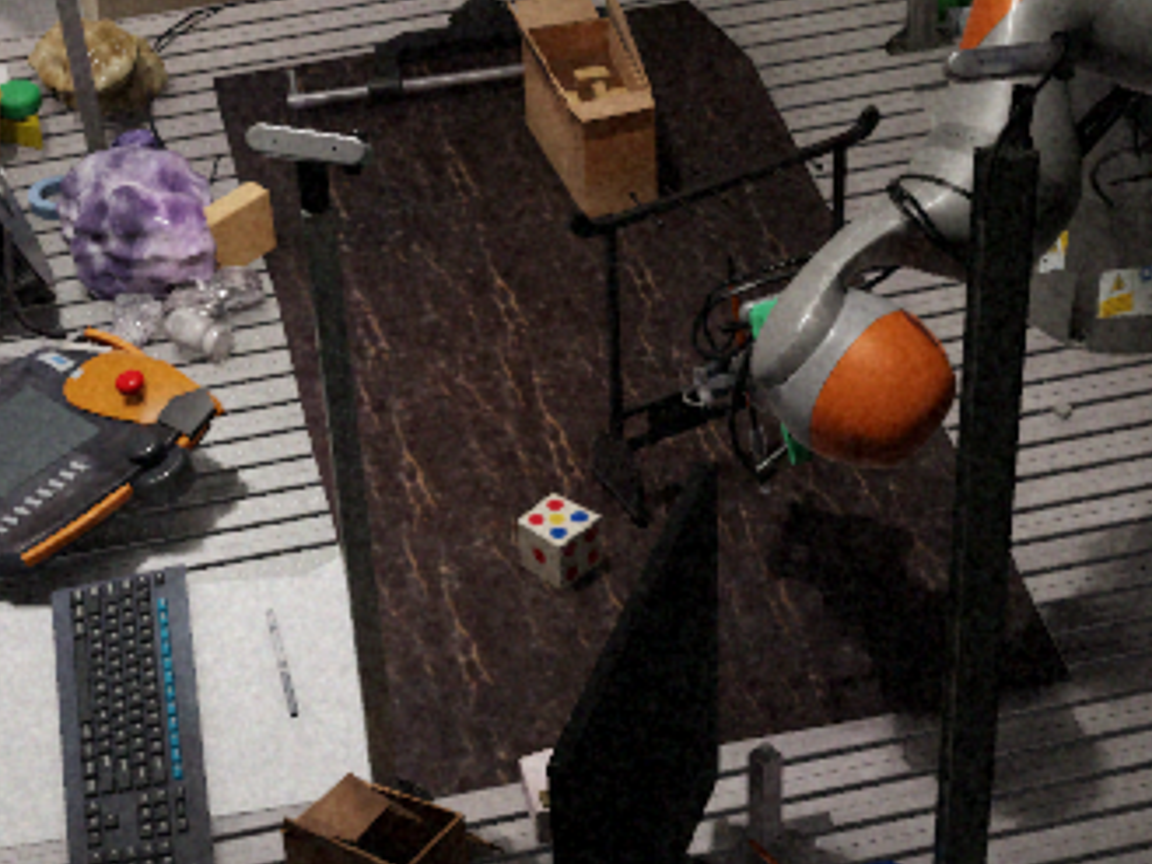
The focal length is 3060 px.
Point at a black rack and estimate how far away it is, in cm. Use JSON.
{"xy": [674, 418], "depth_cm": 285.9}
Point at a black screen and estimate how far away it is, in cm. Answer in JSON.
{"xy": [632, 792], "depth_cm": 219.8}
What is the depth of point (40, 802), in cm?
262.8
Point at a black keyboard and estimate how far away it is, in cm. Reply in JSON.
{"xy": [152, 764], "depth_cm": 262.8}
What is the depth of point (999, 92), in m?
2.411
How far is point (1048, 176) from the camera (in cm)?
240.2
